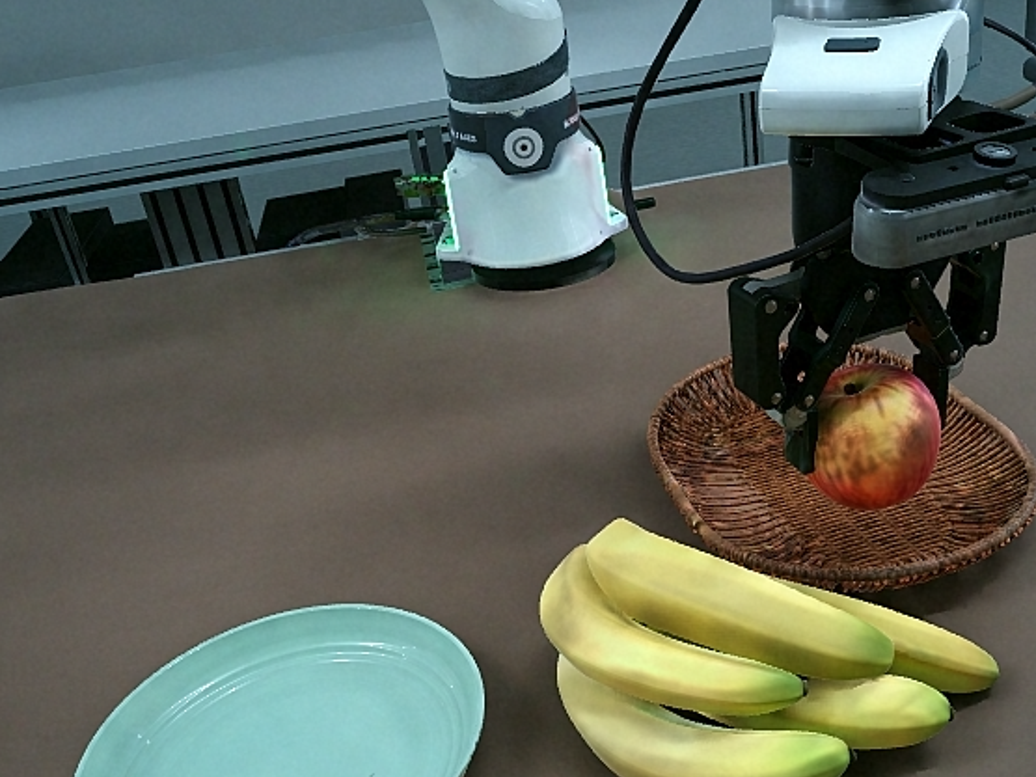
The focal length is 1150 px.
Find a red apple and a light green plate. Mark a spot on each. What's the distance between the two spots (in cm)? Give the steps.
Red apple: at (869, 461), depth ≈ 55.8 cm
Light green plate: at (313, 751), depth ≈ 57.7 cm
Gap in the image plane ≈ 31.0 cm
Depth gap = 57.7 - 55.8 = 1.9 cm
Straight-line distance = sqrt(gap in the image plane^2 + depth gap^2) = sqrt(31.0^2 + 1.9^2) = 31.1 cm
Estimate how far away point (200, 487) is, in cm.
84.0
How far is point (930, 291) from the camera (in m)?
0.547
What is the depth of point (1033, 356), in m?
0.849
